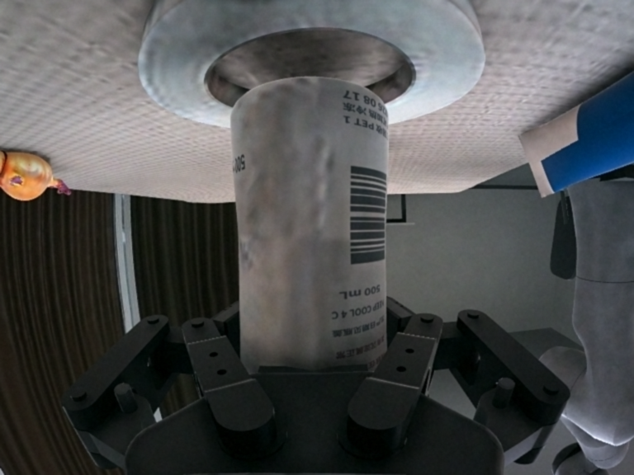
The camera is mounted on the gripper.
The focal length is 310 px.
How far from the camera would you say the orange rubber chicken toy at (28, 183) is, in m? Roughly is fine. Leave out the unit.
0.16
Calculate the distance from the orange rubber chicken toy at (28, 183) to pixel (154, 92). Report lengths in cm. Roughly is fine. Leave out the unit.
17
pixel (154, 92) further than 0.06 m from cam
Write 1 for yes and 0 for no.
1
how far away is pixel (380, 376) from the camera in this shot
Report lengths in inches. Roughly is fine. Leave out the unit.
3
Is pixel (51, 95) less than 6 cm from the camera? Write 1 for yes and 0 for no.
0
